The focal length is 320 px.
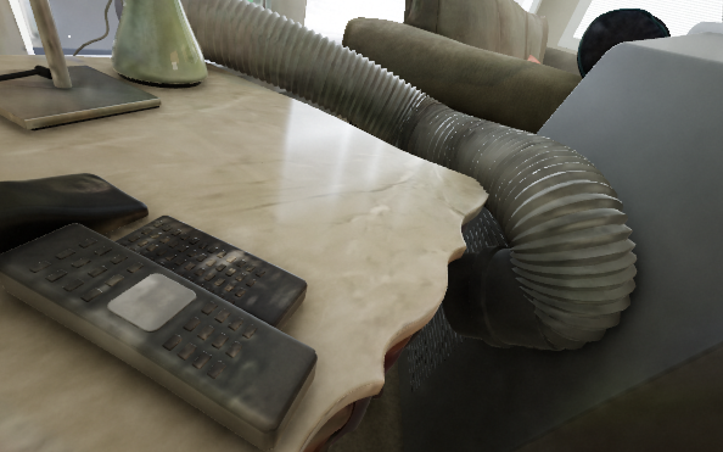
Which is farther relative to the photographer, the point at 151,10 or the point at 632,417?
the point at 151,10

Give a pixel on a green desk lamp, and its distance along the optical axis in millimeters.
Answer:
(151, 28), 464 millimeters

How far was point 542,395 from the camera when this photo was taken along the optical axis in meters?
0.415

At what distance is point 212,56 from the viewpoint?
63.2 cm

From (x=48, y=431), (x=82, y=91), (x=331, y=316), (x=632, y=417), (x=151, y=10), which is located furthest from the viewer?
(x=151, y=10)

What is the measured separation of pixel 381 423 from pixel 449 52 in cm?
92.9

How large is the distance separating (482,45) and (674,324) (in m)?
1.054

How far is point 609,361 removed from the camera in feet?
1.170

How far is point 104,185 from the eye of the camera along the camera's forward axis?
264mm

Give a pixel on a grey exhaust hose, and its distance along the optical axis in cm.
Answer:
(569,223), 34.7 cm

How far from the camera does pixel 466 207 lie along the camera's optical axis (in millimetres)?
415

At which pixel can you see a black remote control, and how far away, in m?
(160, 310), 0.173 m

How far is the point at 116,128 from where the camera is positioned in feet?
1.220

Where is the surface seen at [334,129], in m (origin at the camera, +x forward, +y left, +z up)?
(0.528, 0.045, 0.156)

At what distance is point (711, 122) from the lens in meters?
0.358

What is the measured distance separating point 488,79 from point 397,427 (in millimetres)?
854

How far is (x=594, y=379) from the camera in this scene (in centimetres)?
36.3

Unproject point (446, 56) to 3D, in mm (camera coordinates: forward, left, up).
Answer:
(858, -221, 443)

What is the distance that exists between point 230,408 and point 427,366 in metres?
0.619

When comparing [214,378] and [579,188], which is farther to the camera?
[579,188]

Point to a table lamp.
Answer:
(84, 93)
